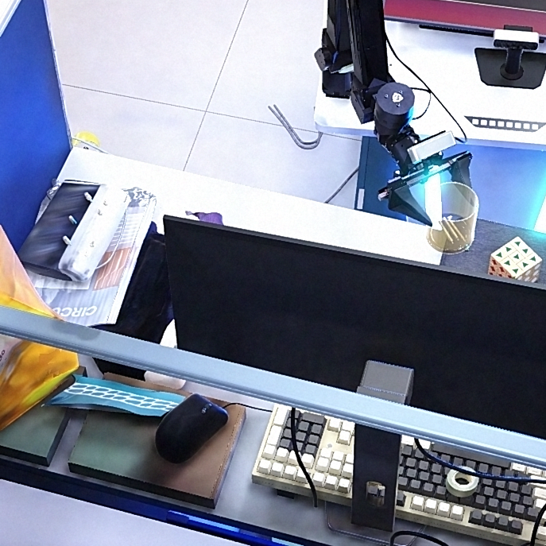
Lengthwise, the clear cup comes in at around 0.11 metres.
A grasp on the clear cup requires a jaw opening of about 0.07 metres.
